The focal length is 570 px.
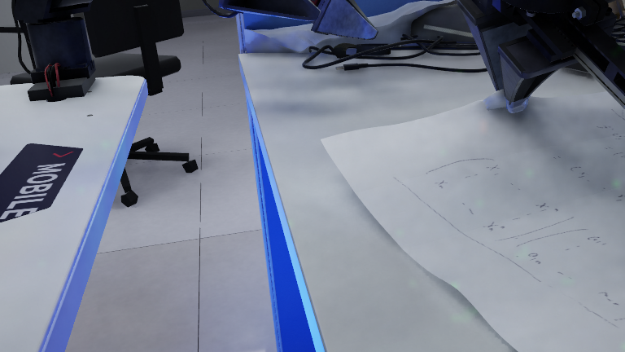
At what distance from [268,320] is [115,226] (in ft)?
2.704

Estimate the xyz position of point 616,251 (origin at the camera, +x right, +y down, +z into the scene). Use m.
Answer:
(0.143, 0.035, 0.270)

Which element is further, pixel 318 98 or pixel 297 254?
pixel 318 98

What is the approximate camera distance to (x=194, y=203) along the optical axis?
83.73 inches

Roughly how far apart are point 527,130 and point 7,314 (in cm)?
32.1

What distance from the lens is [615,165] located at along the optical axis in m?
0.354

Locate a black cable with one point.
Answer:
(345, 67)

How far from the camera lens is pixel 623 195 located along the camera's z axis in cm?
32.1

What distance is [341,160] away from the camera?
1.146 ft

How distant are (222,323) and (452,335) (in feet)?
4.241

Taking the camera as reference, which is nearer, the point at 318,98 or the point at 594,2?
the point at 594,2

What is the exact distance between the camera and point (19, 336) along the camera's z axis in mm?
232

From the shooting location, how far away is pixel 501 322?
0.227m

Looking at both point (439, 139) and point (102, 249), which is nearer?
point (439, 139)

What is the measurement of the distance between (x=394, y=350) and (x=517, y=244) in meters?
0.099

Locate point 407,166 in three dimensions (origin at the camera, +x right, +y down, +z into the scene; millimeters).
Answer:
(57, -6, 347)

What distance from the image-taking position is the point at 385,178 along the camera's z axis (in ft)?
1.108

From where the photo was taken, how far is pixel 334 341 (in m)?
0.229
